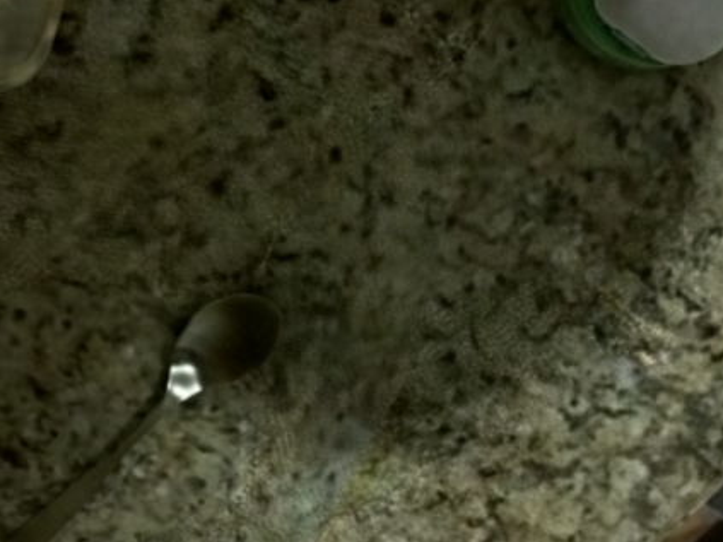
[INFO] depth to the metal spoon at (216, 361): 24.6cm
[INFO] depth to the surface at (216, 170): 22.3cm
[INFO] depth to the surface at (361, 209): 23.5cm
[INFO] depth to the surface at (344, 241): 23.9cm
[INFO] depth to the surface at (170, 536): 27.9cm
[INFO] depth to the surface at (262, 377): 25.5cm
